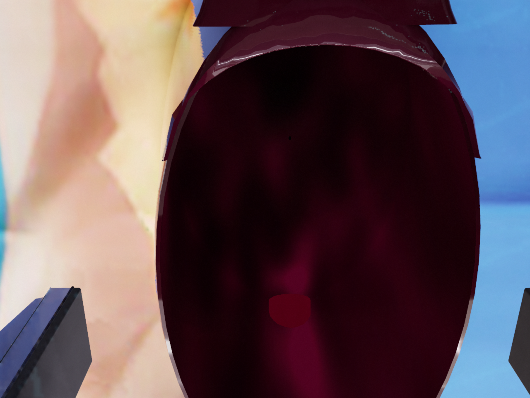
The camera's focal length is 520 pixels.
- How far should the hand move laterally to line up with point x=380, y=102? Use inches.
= right 1.7
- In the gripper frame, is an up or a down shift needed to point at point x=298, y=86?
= up
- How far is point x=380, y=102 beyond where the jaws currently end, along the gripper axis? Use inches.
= 4.6
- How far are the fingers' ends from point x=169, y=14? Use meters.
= 0.143
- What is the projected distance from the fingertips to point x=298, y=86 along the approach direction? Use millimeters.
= 117
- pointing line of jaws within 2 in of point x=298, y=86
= yes
